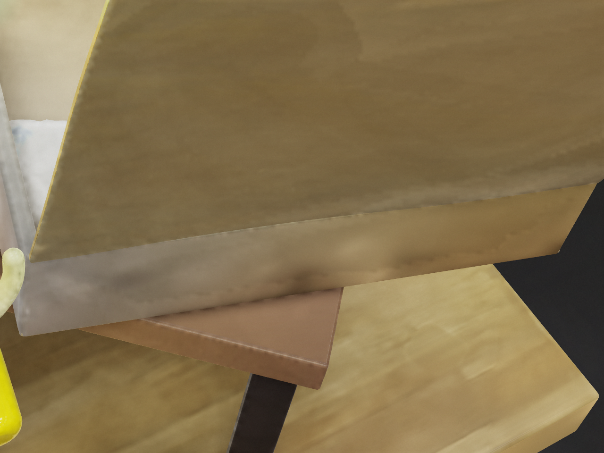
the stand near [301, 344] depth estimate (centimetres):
58.6
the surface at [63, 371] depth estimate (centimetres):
72.8
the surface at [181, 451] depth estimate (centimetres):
71.3
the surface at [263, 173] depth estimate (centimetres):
48.6
